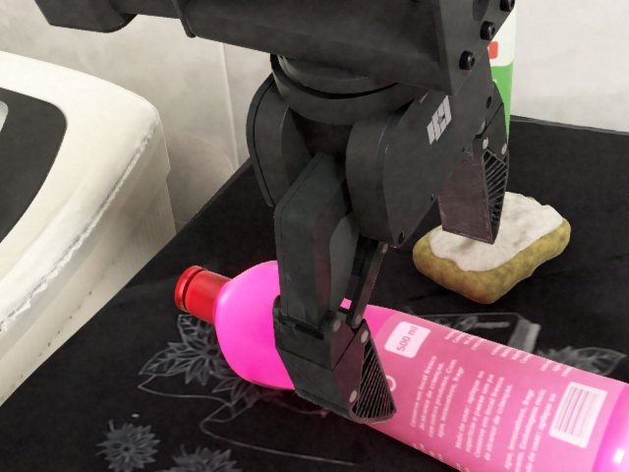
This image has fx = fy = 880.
From the camera's point of view, which is nearer: the surface at column 623, row 133 or the surface at column 49, row 148? the surface at column 623, row 133
Which one is more in the foreground, the surface at column 106, row 291 or the surface at column 306, row 140? the surface at column 306, row 140
How far away from the viewer does the surface at column 489, row 432 sit? approx. 39.2 cm
what's the real distance the surface at column 49, row 148 to the surface at column 489, row 432 approx. 55.6 cm
